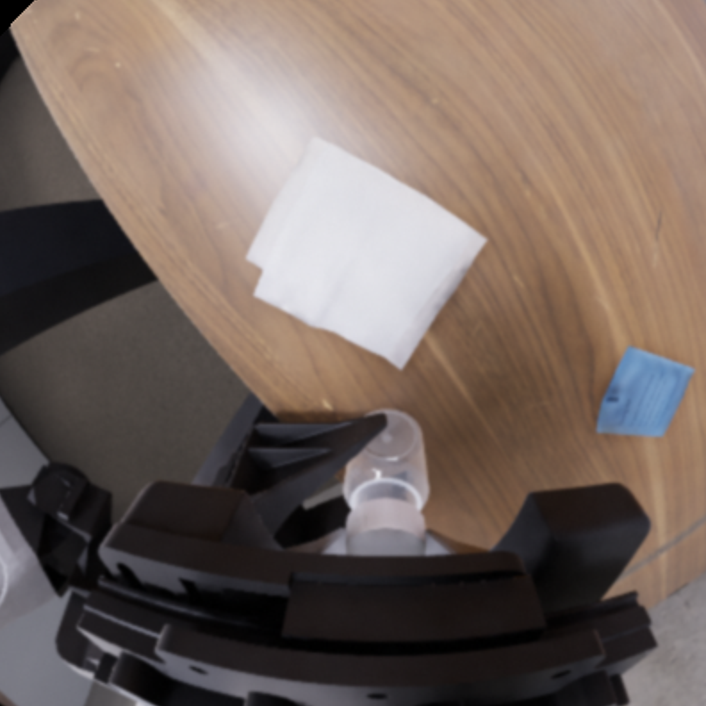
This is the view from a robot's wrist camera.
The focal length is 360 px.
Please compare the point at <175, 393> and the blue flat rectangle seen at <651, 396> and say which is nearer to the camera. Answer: blue flat rectangle seen at <651, 396>
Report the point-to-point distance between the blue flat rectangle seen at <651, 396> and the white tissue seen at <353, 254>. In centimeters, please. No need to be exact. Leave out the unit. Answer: 23
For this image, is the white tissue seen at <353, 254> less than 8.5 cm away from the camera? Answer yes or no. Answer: no
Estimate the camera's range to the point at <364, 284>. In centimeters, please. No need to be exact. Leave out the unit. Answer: 19
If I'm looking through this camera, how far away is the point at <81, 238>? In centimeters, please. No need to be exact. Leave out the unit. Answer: 43
